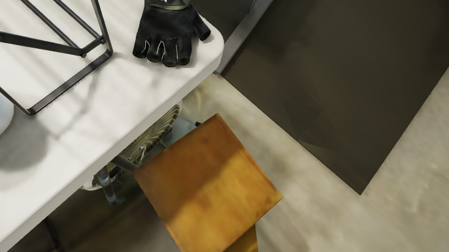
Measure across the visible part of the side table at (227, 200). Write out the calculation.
Real size ≈ 29.0 cm
Opposite edges: (173, 238), (265, 174)
Size in the image = √((265 - 173)² + (238 - 174)²) = 112 px
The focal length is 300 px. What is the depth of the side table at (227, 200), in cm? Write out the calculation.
Depth = focal length × real size / size in the image = 300 × 29.0 / 112 = 77.7 cm
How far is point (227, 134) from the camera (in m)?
0.854
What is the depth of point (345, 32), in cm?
174.0
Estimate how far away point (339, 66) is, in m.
1.643
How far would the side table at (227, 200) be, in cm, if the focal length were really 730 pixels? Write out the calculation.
Depth = focal length × real size / size in the image = 730 × 29.0 / 112 = 189.0 cm
